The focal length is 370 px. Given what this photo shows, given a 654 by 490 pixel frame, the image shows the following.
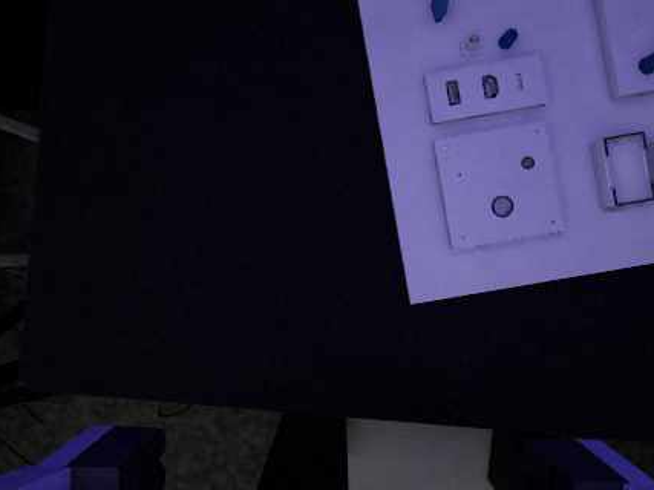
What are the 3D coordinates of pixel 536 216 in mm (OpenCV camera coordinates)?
(206, -28, 354)

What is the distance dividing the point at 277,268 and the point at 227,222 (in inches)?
2.78

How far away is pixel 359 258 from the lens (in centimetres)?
37.6

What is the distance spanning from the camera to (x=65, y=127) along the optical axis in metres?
0.39

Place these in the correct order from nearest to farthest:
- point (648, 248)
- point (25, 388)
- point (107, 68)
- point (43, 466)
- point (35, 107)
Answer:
point (43, 466)
point (648, 248)
point (107, 68)
point (25, 388)
point (35, 107)

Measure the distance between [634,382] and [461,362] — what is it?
6.95 inches

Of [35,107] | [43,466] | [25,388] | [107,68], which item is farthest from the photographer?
[35,107]

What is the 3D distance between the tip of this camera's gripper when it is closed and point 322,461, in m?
0.65

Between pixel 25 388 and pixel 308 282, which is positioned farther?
pixel 25 388

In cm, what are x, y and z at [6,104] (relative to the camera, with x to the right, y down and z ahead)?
(-97.0, -42.5, 114.1)

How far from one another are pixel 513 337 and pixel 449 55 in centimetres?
29.3

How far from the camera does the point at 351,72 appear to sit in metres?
0.38

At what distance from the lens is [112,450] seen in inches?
2.73

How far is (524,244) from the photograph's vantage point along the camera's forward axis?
1.192 feet

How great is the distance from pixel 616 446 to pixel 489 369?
1.12 m

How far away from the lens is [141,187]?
38.5 centimetres

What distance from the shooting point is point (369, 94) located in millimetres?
377

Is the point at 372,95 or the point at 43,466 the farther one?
the point at 372,95

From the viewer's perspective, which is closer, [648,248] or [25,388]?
[648,248]

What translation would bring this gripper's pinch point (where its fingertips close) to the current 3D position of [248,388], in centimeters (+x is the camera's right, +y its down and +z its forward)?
(-8.4, 9.9, 29.8)

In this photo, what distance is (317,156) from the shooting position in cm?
37.9

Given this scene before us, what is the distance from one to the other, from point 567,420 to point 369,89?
0.39 m

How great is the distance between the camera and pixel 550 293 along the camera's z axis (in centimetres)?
36.9

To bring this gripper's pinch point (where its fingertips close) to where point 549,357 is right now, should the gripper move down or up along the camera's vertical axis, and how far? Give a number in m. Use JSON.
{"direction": "down", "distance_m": 0.067}

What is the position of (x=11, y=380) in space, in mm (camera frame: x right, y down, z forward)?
(-405, 174, 483)

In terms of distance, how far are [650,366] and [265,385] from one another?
0.39 metres

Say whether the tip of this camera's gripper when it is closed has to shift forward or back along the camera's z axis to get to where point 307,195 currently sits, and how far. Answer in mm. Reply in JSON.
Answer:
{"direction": "forward", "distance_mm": 297}
